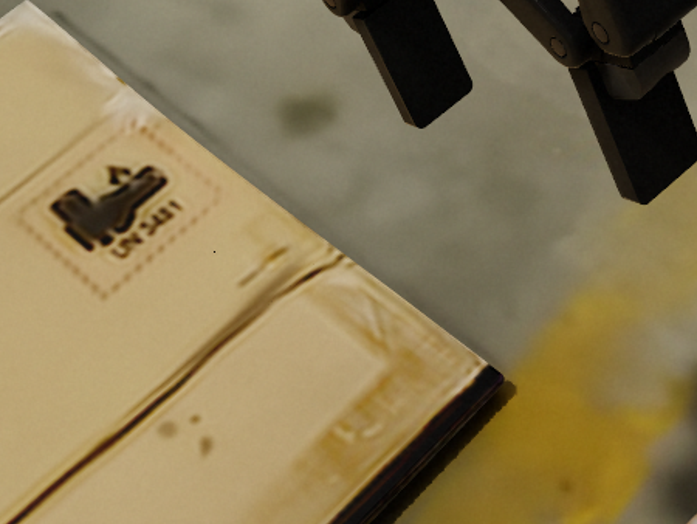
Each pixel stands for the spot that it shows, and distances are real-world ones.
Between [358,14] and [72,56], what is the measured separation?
49.8cm

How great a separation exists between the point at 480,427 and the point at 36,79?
350 mm

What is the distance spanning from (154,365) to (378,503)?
14.3 centimetres

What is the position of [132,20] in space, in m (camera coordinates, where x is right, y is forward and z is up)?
(-0.138, 0.866, 0.154)

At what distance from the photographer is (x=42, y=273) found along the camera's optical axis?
74.5cm

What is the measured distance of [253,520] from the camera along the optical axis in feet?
2.148

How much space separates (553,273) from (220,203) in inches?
7.48

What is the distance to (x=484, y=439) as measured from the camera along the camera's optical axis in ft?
2.239

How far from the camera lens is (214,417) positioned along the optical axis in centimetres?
68.7

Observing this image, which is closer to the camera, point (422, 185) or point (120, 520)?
point (120, 520)

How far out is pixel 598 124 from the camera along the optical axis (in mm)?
295

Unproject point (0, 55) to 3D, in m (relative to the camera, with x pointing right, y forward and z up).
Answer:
(-0.214, 0.837, 0.127)

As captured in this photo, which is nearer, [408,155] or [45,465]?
[45,465]

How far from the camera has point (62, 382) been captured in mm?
706

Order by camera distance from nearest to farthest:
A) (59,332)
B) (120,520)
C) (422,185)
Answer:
(120,520), (59,332), (422,185)

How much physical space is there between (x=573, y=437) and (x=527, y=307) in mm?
80

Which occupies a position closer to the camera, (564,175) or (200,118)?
(564,175)

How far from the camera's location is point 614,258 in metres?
0.730

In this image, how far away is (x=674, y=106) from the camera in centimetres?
30.1

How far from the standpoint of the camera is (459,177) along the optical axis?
2.529ft

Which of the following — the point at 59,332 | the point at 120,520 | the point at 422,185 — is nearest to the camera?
the point at 120,520

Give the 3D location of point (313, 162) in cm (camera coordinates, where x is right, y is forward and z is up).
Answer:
(-2.0, 78.9, 5.9)

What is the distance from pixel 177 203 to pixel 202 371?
0.109m
